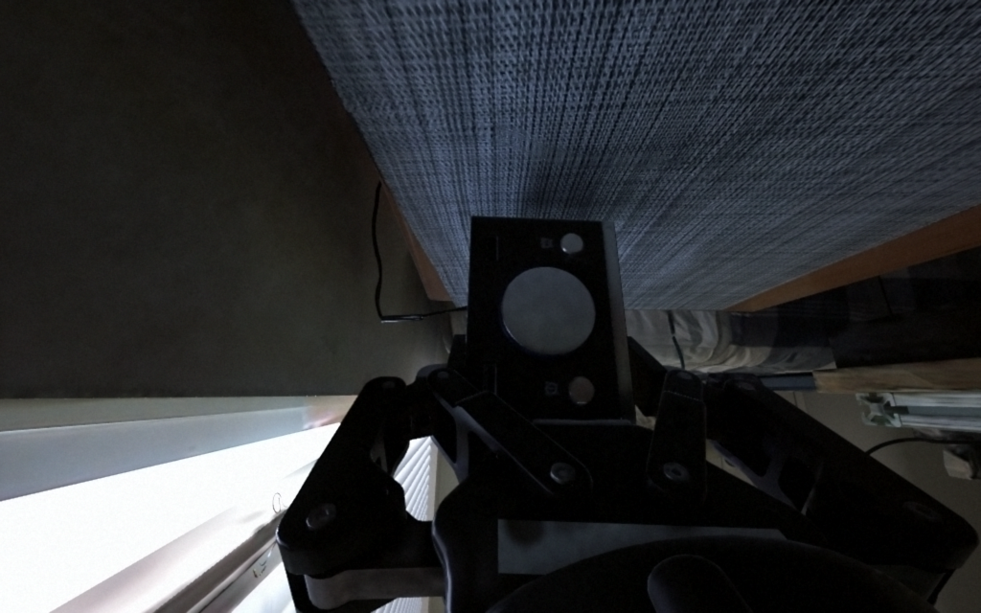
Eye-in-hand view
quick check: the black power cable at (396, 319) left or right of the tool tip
left
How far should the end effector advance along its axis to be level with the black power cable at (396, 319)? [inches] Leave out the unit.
1.2
